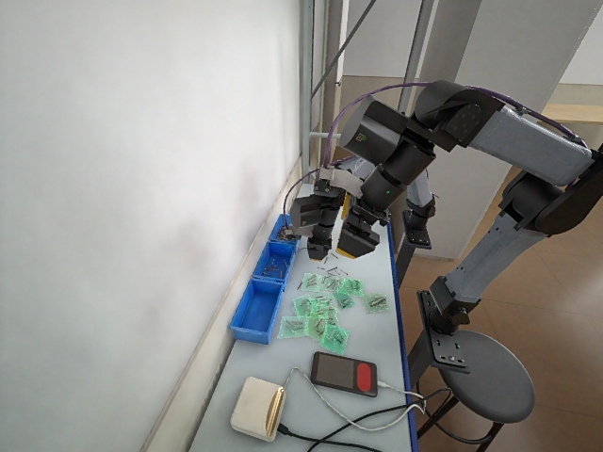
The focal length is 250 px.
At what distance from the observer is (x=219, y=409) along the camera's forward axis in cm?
50.1

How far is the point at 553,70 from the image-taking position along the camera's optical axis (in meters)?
1.140

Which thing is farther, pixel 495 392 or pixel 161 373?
pixel 495 392

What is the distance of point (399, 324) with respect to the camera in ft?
2.128

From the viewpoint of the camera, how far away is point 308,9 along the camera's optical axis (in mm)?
843

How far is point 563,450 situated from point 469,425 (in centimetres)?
36.6

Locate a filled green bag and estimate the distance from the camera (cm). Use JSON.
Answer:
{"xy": [382, 305], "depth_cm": 68.4}

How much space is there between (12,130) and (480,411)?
3.898 feet

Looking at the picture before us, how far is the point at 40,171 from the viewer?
0.196 meters

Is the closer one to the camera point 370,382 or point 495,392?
point 370,382

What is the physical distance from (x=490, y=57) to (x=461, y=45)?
5.87 inches

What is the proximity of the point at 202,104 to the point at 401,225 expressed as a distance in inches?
70.76

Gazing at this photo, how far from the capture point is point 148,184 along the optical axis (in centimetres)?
30.4

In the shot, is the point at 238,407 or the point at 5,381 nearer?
the point at 5,381

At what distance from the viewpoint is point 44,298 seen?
0.691 feet

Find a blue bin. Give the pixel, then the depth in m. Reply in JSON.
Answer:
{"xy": [266, 300], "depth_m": 0.698}

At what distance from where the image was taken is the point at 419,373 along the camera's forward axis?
0.763m

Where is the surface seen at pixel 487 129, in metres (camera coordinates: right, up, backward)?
(0.228, 0.118, -0.306)

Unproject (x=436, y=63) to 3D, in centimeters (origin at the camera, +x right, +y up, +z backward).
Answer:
(84.8, 102.0, -156.9)
